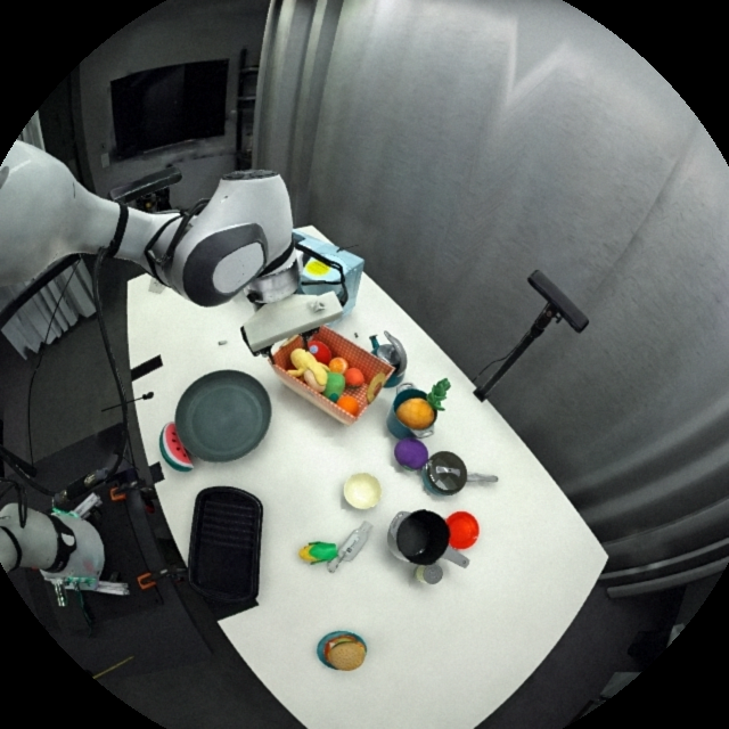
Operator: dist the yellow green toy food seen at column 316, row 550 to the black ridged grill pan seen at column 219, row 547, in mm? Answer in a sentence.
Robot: Measured in 3D, the distance from the yellow green toy food seen at column 316, row 550 to the black ridged grill pan seen at column 219, row 547 is 211 mm.
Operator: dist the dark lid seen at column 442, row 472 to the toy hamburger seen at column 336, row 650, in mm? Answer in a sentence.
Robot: Measured in 3D, the distance from the dark lid seen at column 442, row 472 to the toy hamburger seen at column 336, row 650 is 456 mm.
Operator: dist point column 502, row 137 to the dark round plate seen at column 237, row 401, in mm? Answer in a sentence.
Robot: Measured in 3D, the distance from point column 502, row 137 to the dark round plate seen at column 237, row 401 is 1268 mm.
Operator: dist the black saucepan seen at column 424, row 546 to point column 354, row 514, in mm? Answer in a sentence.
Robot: Measured in 3D, the distance from the black saucepan seen at column 424, row 546 to point column 354, row 514 is 174 mm.
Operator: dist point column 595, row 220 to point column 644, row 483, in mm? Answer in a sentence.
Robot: Measured in 3D, the distance from point column 595, row 220 to point column 644, row 483 is 1137 mm.
